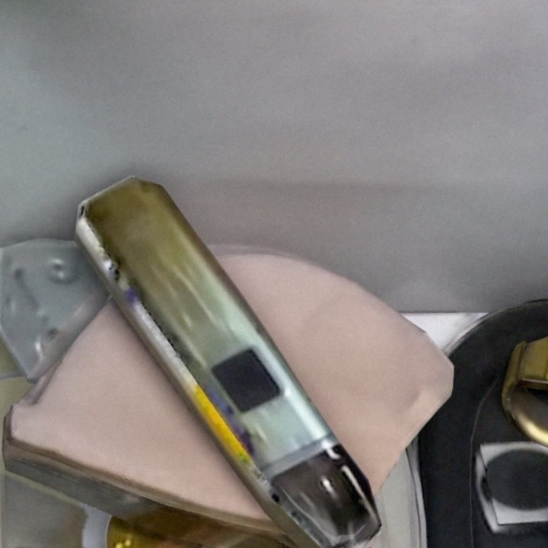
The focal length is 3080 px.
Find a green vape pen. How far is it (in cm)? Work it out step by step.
Pixel: (241, 378)
Edge pixels: (185, 402), (274, 340)
Size in the image = sqrt((274 - 185)^2 + (402 - 340)^2) = 108 px
Actual size ≈ 2.7 cm
Distance = focal length * actual size / size in the image = 3080 * 2.7 / 108 = 77.0 cm
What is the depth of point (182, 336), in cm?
77.4
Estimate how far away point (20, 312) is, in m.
0.815
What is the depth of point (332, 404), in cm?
78.5
